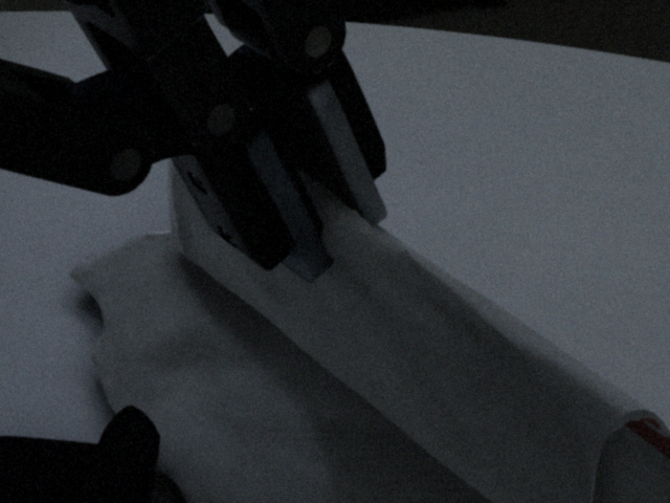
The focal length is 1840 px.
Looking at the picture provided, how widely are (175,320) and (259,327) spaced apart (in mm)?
19

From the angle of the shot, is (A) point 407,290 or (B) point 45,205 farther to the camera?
(B) point 45,205

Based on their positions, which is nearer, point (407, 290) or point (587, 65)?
point (407, 290)

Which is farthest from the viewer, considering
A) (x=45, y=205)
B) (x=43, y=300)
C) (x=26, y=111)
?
(x=45, y=205)

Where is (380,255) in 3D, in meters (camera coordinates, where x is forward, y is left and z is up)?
(0.330, -0.008, -0.001)

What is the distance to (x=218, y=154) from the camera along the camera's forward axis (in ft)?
1.024

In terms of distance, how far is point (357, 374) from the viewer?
0.375m

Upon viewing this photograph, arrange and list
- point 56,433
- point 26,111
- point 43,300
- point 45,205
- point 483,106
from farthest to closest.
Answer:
point 483,106 → point 45,205 → point 43,300 → point 56,433 → point 26,111

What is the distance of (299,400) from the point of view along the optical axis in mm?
399

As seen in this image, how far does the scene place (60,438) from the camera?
0.399 m

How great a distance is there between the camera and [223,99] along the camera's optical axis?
0.992ft

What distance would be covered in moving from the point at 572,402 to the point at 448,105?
24.3 cm

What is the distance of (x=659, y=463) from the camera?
1.003 feet

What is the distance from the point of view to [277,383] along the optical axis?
0.406 meters

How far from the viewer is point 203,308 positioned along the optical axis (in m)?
0.429

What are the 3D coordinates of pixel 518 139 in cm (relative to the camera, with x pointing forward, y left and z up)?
(52.3, -5.2, 3.2)

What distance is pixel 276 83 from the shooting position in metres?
0.317

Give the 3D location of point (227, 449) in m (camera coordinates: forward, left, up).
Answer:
(0.383, 0.022, -0.041)

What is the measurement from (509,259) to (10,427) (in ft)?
0.447

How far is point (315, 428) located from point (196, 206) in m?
0.061

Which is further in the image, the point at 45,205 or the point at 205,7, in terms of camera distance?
the point at 45,205

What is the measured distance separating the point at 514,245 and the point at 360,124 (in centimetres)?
15.0

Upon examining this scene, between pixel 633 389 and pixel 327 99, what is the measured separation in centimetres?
13.5
